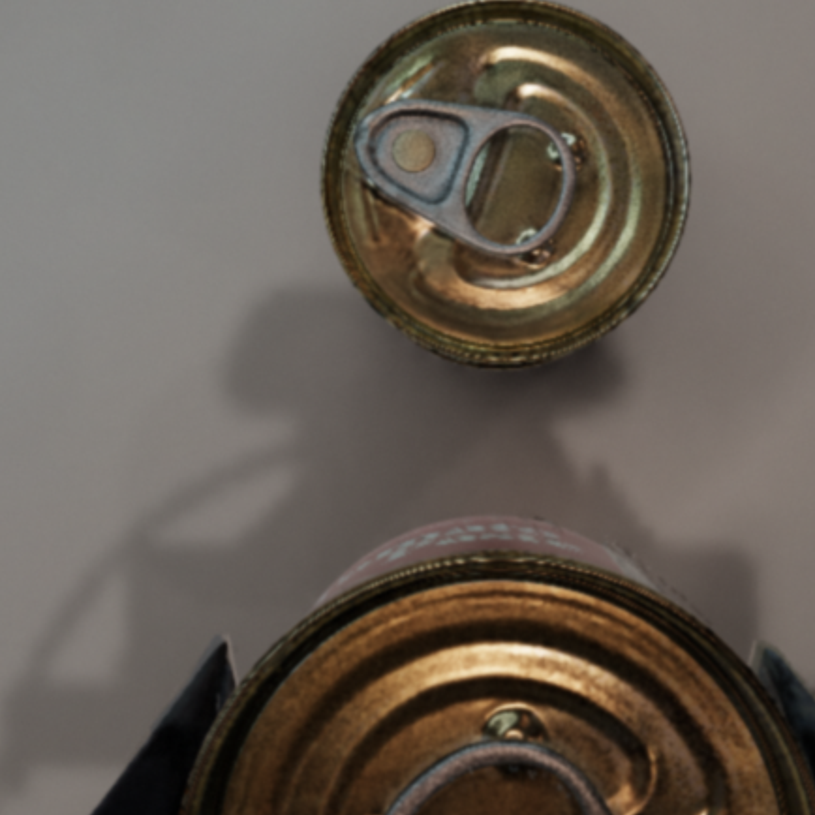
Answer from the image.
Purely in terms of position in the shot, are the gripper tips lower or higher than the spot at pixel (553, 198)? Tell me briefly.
In the shot, the gripper tips appear lower than the spot at pixel (553, 198).
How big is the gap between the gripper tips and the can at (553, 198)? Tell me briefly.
The fingertips are 0.074 metres from the can at (553, 198).
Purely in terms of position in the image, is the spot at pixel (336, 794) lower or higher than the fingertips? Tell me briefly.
In the image, the spot at pixel (336, 794) appears lower than the fingertips.
